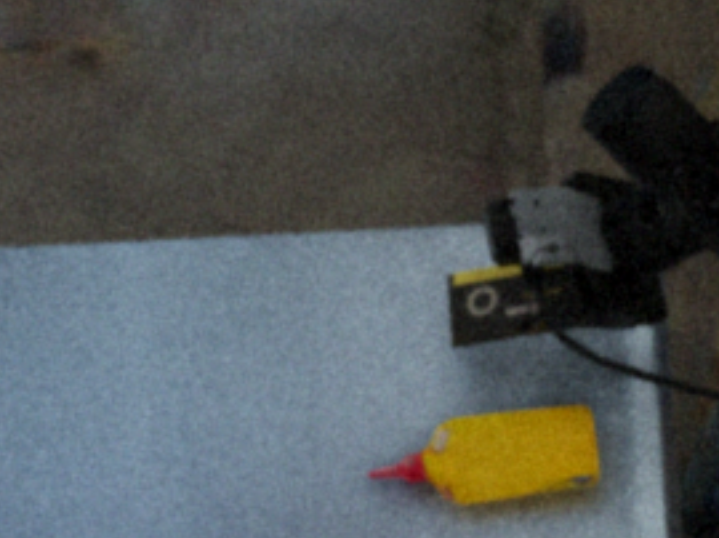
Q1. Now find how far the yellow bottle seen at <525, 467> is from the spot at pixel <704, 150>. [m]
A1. 0.28 meters

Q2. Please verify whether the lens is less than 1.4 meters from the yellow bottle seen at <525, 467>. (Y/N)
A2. N

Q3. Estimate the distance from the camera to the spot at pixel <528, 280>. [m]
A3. 2.00 meters

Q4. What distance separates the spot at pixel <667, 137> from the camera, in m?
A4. 1.93 meters

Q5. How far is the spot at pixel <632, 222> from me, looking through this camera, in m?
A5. 2.01 meters

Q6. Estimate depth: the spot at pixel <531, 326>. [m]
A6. 2.08 meters

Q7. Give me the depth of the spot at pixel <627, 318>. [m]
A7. 2.04 meters

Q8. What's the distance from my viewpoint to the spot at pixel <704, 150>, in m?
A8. 1.94 meters

